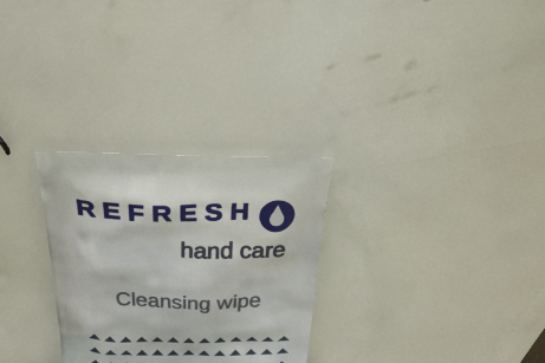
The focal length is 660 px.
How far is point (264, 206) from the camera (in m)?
0.149
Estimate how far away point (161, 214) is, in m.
0.149
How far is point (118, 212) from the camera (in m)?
0.149
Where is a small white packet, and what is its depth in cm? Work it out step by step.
Location: (173, 302)
Endpoints: (53, 283), (315, 285)
Span in pixels = √((315 - 53)² + (285 - 283)²) = 262 px
True span ≈ 6.5 cm
Distance from the camera = focal length × true span / span in pixels = 660 × 6.5 / 262 = 16.4 cm
